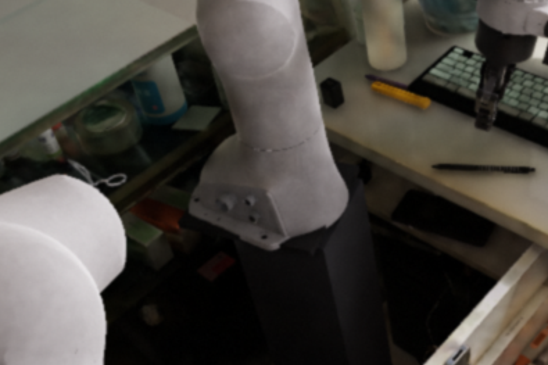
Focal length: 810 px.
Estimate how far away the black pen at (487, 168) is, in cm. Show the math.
Actual span ≈ 14.4 cm
Opposite edges: (431, 166), (535, 170)
Span in the image = √((535 - 431)² + (170 - 166)²) = 104 px
Distance from the camera = focal length × actual span / span in the image = 810 × 14.4 / 104 = 112.2 cm
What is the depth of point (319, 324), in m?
1.188
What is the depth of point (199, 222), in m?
1.114
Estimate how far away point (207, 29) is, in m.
0.819
